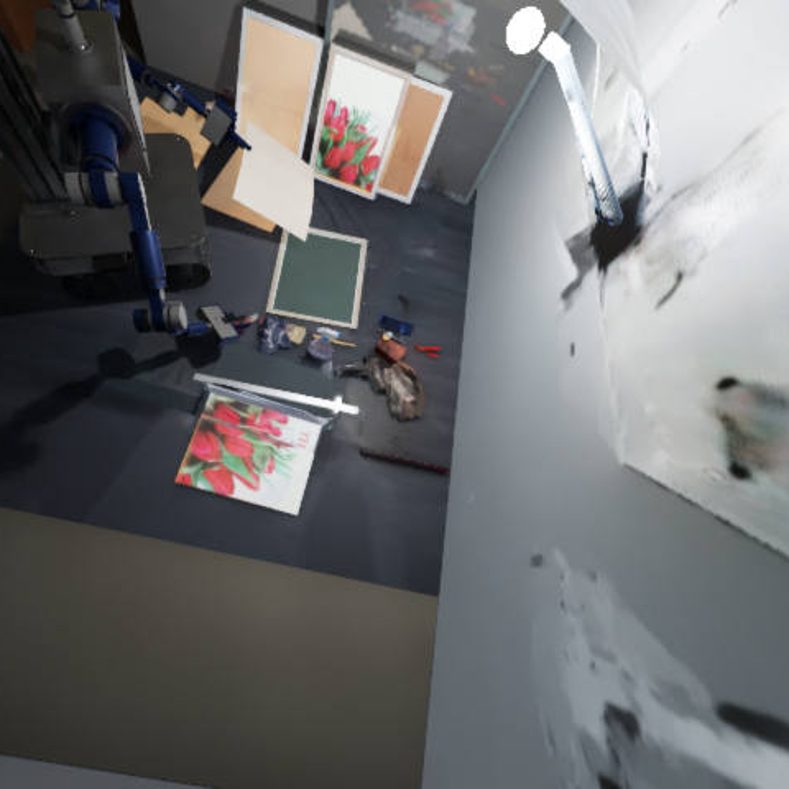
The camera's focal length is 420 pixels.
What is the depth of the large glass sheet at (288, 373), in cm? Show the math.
Physical size ≈ 50.4 cm
Endpoints: (218, 359), (345, 386)
Size in the image = sqrt((345 - 218)^2 + (386 - 359)^2) = 130 px
Depth = focal length * physical size / size in the image = 420 * 50.4 / 130 = 162.8 cm
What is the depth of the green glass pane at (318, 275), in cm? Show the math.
Physical size ≈ 33.6 cm
Endpoints: (281, 268), (356, 283)
Size in the image = sqrt((356 - 281)^2 + (283 - 268)^2) = 76 px
Depth = focal length * physical size / size in the image = 420 * 33.6 / 76 = 185.7 cm
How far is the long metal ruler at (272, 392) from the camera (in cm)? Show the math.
Physical size ≈ 64.0 cm
Endpoints: (194, 376), (358, 410)
Size in the image = sqrt((358 - 194)^2 + (410 - 376)^2) = 167 px
Depth = focal length * physical size / size in the image = 420 * 64.0 / 167 = 161.0 cm
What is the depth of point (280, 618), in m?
1.350
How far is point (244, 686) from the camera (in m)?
1.270
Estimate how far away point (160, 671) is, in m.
1.248
